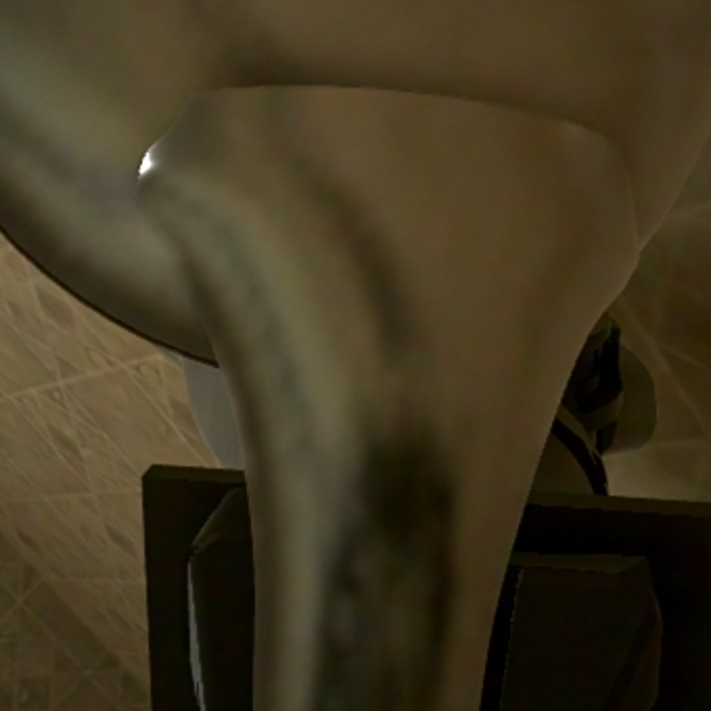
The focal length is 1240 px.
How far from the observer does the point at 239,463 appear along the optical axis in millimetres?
387

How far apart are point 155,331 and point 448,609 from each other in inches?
1.58

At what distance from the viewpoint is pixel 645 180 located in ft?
0.41

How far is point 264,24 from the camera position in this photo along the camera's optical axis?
106mm

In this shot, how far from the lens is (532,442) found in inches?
4.49

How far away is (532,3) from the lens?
4.48 inches

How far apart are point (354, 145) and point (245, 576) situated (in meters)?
0.09

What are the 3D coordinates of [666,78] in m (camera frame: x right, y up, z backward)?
(0.032, 0.028, -0.125)

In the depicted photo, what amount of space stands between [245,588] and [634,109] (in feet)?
0.29

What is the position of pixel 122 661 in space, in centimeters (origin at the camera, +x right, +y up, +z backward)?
(-34.9, -45.9, -188.5)

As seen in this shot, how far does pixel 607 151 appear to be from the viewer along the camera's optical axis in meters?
0.12

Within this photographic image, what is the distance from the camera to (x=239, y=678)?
16.3cm

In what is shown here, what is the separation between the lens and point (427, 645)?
4.48 inches

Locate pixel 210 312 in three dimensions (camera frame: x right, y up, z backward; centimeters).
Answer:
(-1.3, 0.4, -11.4)

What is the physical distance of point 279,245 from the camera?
10.6cm
